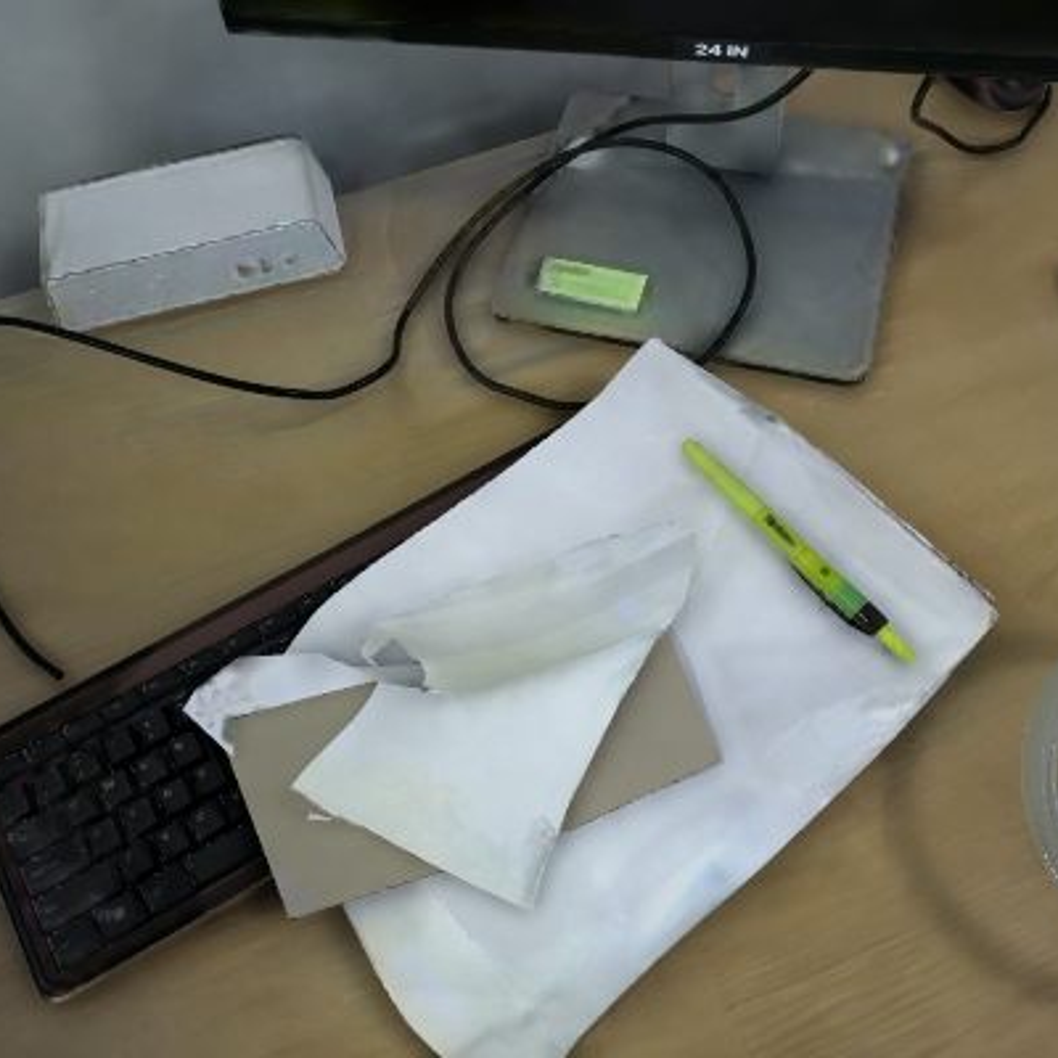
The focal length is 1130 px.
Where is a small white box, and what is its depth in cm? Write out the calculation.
Location: (152, 268)
Edge pixels: (40, 265), (332, 198)
Size in pixels = sqrt((332 - 40)**2 + (265 - 198)**2) = 300 px
True size ~ 18.4 cm
Distance from the camera = focal length * true size / size in pixels = 1130 * 18.4 / 300 = 69.3 cm
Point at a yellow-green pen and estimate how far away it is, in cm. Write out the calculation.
Location: (768, 517)
Edge pixels: (683, 441), (800, 552)
Size in pixels = sqrt((800 - 683)**2 + (552 - 441)**2) = 161 px
True size ~ 8.3 cm
Distance from the camera = focal length * true size / size in pixels = 1130 * 8.3 / 161 = 58.3 cm
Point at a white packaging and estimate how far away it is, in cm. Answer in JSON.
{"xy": [625, 472], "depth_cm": 59.3}
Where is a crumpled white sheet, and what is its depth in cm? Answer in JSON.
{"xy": [427, 747], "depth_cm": 53.1}
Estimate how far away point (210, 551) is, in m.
0.653
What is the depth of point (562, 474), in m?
0.599
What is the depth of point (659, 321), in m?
0.698
